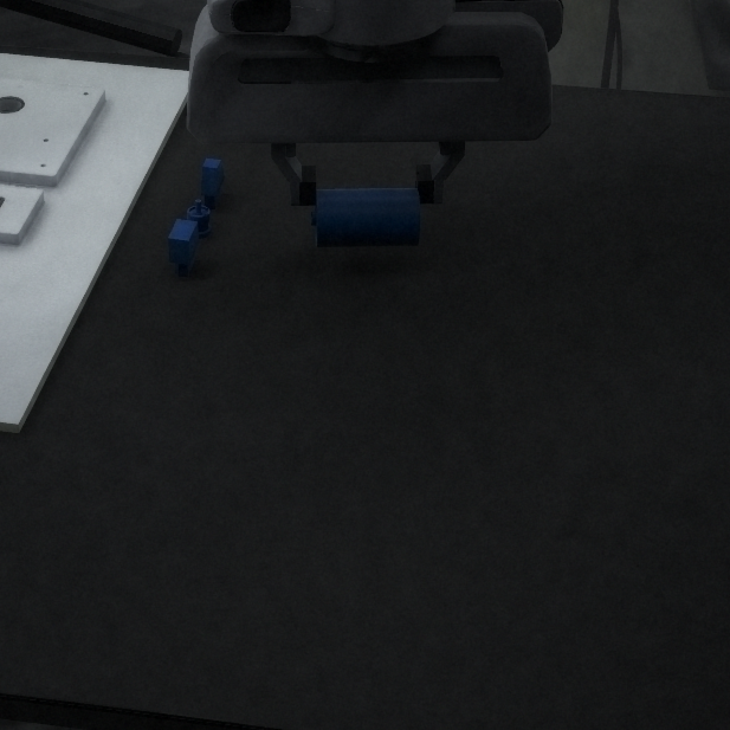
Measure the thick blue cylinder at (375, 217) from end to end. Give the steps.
Actual span ≈ 6.2 cm
Edges: (311, 217), (420, 217)
Span in pixels = 420 − 311 = 109 px
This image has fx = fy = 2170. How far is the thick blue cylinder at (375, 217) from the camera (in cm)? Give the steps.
Depth = focal length × actual span ÷ span in pixels = 2170 × 6.2 ÷ 109 = 123.4 cm
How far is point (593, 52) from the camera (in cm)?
214.5
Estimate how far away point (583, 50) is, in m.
2.148
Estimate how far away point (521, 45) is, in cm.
115.9
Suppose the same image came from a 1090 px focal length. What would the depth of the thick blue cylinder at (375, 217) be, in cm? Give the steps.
Depth = focal length × actual span ÷ span in pixels = 1090 × 6.2 ÷ 109 = 62.0 cm
